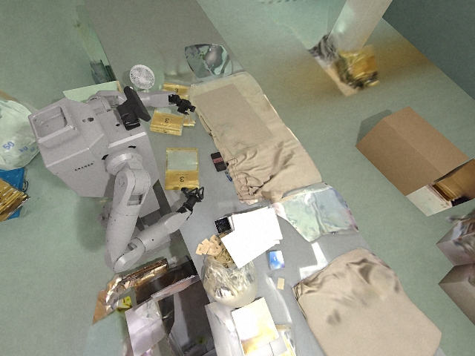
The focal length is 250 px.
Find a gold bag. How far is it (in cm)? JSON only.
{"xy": [181, 162], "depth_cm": 185.6}
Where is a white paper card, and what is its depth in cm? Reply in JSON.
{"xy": [256, 240], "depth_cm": 154.6}
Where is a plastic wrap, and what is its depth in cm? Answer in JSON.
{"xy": [319, 216], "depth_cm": 181.6}
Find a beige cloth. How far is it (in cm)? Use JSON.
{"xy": [230, 108], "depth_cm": 215.2}
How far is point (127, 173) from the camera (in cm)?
101.0
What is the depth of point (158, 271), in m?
1.973
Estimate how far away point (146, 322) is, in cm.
152.1
